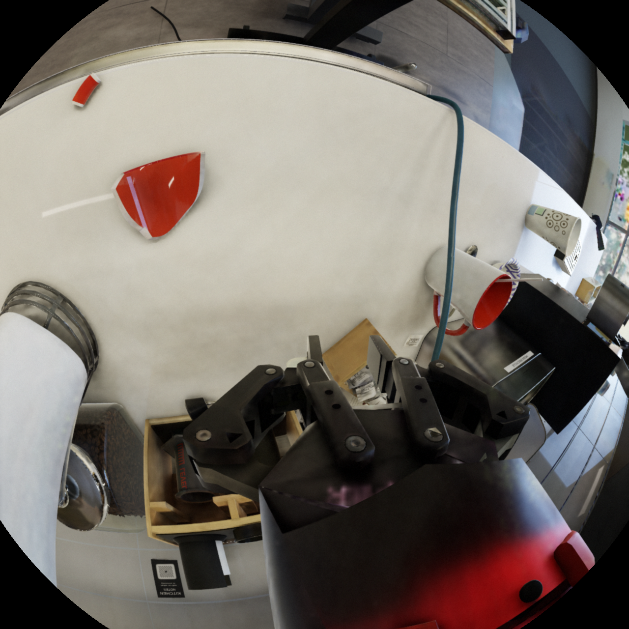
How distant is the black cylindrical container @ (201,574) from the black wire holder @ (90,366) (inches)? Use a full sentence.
The black wire holder @ (90,366) and the black cylindrical container @ (201,574) are 11.9 in apart.
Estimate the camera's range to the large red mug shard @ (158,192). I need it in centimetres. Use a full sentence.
The large red mug shard @ (158,192) lies at roughly 19.1 cm from the camera.
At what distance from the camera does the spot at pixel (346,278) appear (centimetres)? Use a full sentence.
In this image, the depth of the spot at pixel (346,278) is roughly 32.9 cm.
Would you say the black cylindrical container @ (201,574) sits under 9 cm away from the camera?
No.
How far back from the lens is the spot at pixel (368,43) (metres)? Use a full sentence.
The spot at pixel (368,43) is at a depth of 0.693 m.
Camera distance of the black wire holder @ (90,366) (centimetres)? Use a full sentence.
In this image, the depth of the black wire holder @ (90,366) is roughly 23.5 cm.
